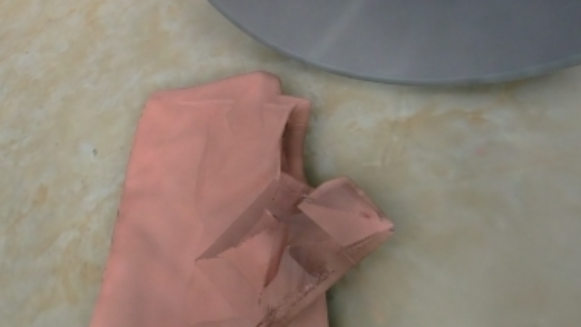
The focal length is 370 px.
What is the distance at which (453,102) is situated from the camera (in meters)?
0.253

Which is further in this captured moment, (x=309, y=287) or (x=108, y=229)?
(x=108, y=229)

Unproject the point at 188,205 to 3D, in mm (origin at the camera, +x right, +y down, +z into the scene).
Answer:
(-66, 25, 220)

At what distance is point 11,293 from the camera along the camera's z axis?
0.769 ft

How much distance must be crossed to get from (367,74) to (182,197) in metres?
0.144

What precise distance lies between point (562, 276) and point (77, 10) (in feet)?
1.424

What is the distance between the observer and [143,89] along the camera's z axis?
28.9 cm

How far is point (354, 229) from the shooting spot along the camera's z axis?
8.18 inches

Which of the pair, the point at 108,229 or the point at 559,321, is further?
the point at 108,229

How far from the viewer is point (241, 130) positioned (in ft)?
0.767

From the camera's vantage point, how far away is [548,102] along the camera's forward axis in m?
0.247

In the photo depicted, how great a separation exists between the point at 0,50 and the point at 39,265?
0.276 m

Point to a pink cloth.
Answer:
[263,251]

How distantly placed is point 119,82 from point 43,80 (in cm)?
9.8

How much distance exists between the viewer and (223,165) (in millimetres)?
227

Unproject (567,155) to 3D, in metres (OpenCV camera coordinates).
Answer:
(0.130, -0.008, 0.236)

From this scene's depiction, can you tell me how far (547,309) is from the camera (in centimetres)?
21.2
